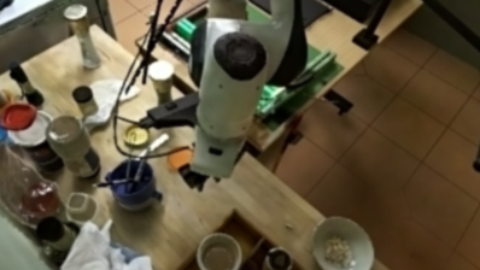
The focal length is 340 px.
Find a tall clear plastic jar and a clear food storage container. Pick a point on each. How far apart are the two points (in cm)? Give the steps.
Tall clear plastic jar: pixel (68, 131), depth ≈ 74.2 cm
Clear food storage container: pixel (221, 251), depth ≈ 79.9 cm
Offset across the image ≈ 43.2 cm
Depth offset = 79.9 − 74.2 = 5.7 cm
Straight-line distance = √(offset across the image² + depth offset²) = √(43.2² + 5.7²) = 43.6 cm
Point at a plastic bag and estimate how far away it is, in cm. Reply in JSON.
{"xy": [33, 205], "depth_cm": 76.2}
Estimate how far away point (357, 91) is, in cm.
228.8
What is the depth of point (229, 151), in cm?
51.2
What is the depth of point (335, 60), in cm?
123.1
